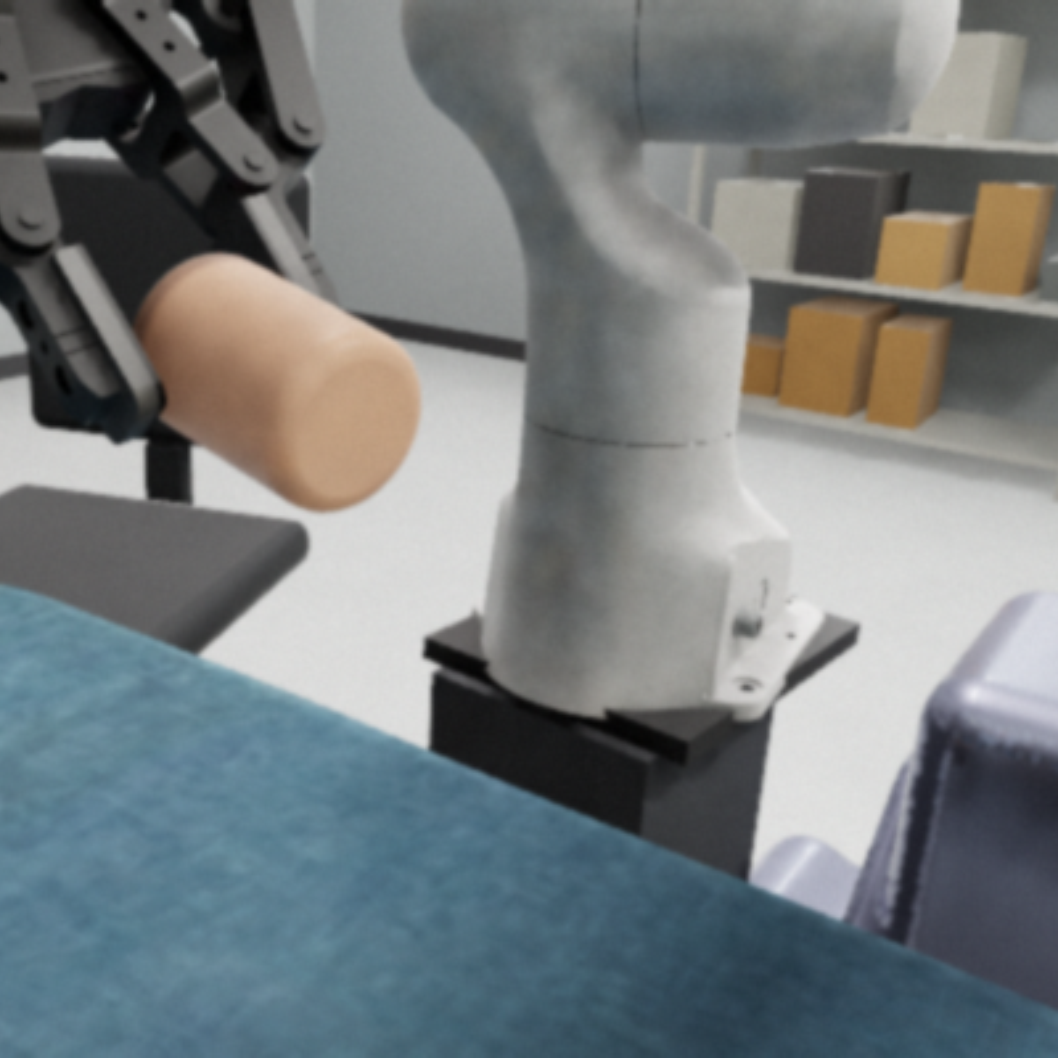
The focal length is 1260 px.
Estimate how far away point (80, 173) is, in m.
1.648
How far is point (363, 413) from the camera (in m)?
0.241
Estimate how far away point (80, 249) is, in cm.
25.7
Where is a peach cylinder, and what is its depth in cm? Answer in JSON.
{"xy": [268, 337], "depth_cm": 23.8}
